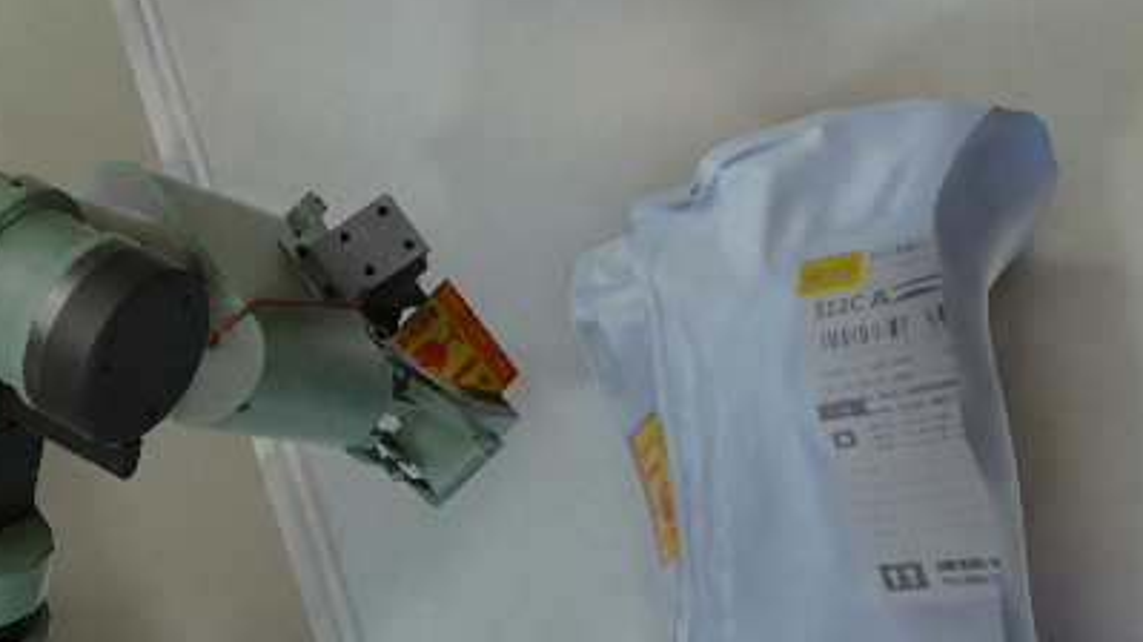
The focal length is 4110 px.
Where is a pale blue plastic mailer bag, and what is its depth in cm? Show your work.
Location: (792, 411)
Endpoints: (590, 369), (996, 369)
Size in pixels = 996 - 590 = 406 px
Actual size ≈ 15.4 cm
Distance from the camera = focal length · actual size / size in pixels = 4110 · 15.4 / 406 = 155.9 cm
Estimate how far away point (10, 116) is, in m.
2.474
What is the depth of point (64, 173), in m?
2.455
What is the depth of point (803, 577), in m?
1.425
